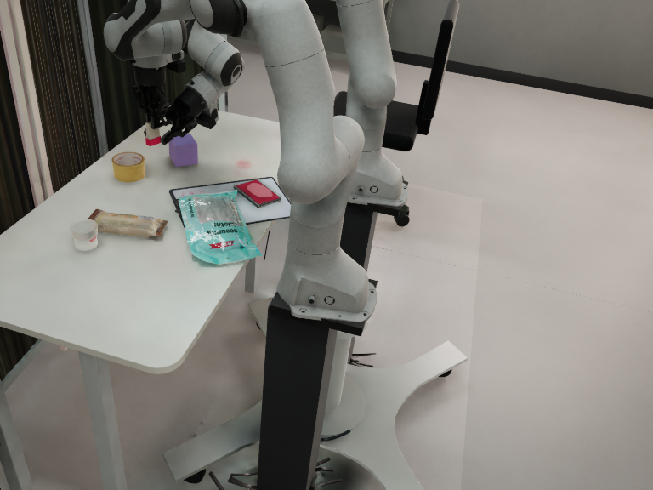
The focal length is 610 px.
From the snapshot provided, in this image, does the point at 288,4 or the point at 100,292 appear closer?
the point at 288,4

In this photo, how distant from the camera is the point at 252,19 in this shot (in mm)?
1042

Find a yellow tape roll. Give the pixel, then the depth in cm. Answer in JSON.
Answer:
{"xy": [123, 164], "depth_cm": 172.9}

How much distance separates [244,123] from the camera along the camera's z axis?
2.06 meters

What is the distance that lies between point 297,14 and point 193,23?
0.67 metres

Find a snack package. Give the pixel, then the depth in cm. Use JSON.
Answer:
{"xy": [133, 227], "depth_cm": 146.4}

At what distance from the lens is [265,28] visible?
3.367 feet

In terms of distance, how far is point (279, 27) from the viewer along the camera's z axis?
1.02 meters

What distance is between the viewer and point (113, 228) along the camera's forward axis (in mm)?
1463

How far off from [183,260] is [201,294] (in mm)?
132

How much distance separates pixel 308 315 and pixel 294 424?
15.17 inches

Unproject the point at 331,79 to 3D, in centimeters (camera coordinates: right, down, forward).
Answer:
(0.8, -29.7, 109.0)

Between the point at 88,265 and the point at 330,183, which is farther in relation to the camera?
the point at 88,265

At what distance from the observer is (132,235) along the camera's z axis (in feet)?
4.84

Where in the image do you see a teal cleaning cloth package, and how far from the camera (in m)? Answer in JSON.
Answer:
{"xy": [216, 234], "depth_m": 1.498}

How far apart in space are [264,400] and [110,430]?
14.27 inches

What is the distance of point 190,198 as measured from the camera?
5.187 feet

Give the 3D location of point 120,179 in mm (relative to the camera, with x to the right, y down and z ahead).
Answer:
(-569, -182, 1677)

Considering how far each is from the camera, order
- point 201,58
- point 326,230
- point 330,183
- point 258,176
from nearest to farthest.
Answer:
point 330,183 < point 326,230 < point 201,58 < point 258,176

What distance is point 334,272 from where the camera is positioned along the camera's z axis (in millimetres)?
1263
